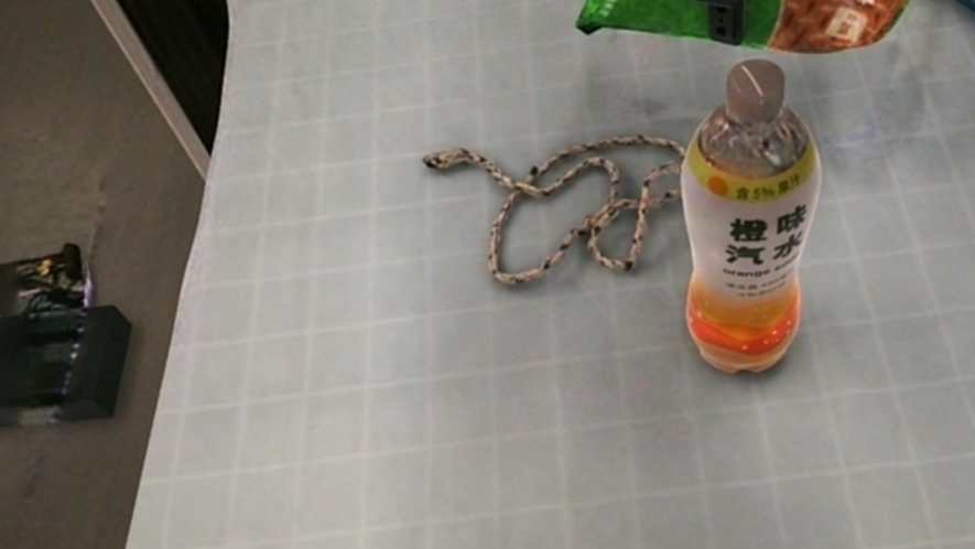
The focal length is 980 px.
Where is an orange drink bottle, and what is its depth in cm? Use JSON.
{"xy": [735, 212], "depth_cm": 45.7}
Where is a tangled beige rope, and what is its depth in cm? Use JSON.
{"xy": [526, 186], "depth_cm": 66.6}
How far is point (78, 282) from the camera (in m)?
1.64
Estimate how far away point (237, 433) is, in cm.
60.9
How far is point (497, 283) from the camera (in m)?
0.64
